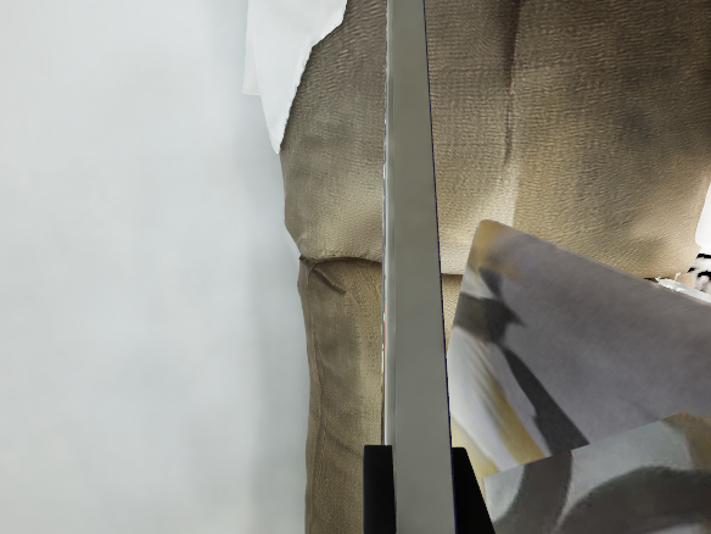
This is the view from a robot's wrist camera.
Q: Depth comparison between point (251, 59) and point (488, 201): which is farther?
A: point (251, 59)
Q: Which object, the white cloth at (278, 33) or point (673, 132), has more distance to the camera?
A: white cloth at (278, 33)
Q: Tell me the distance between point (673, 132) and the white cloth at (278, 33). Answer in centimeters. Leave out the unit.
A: 41.1
